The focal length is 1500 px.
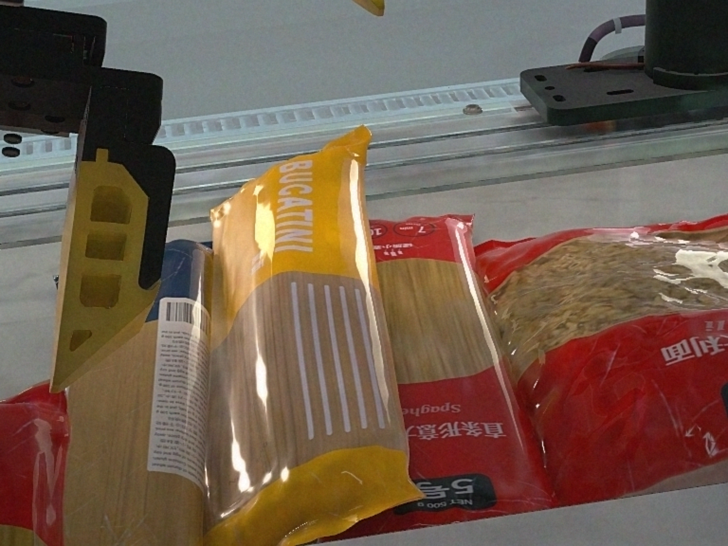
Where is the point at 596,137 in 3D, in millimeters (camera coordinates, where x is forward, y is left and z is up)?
(852, -132, 77)

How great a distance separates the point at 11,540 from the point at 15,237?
0.42 meters

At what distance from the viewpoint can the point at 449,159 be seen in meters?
0.84

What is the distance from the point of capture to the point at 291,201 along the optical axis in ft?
2.16

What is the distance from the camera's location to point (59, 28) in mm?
413

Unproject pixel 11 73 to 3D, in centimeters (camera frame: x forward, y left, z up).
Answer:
(40.4, 9.5, 5.4)

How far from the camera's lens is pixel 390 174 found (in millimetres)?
818

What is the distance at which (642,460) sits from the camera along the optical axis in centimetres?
51.4

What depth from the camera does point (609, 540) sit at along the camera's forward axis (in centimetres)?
41.3

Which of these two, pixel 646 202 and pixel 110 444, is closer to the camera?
pixel 110 444

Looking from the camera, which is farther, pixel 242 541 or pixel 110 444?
pixel 110 444

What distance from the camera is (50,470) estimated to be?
0.43 meters

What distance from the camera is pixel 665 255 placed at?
0.62 metres

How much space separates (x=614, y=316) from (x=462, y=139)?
11.77 inches

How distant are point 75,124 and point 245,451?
143mm

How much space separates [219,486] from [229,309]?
0.12 m

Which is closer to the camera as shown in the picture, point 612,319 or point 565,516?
point 565,516
